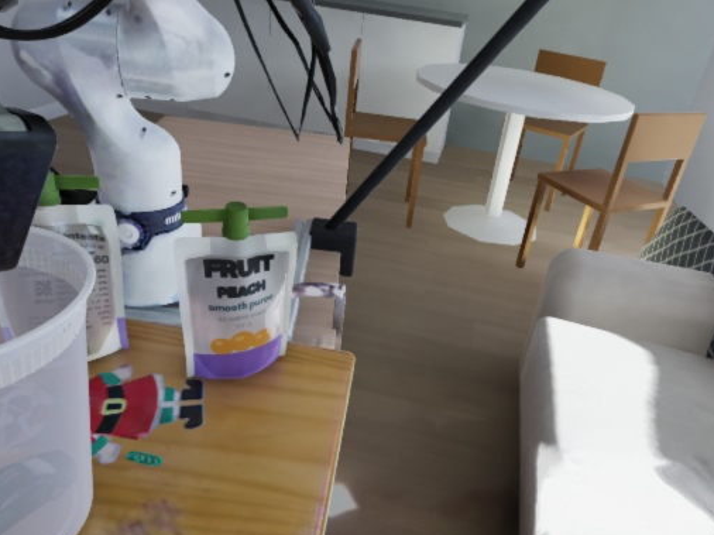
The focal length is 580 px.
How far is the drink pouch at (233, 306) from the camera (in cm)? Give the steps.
Actual size ≈ 7.5 cm
Edge pixels: (180, 309), (290, 303)
Size in the image = √((290 - 180)² + (309 - 303)²) = 110 px
Distance = focal length × actual size / size in the image = 580 × 7.5 / 110 = 39.5 cm
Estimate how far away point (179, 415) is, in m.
0.372
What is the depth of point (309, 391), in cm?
40.8
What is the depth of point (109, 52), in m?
0.670
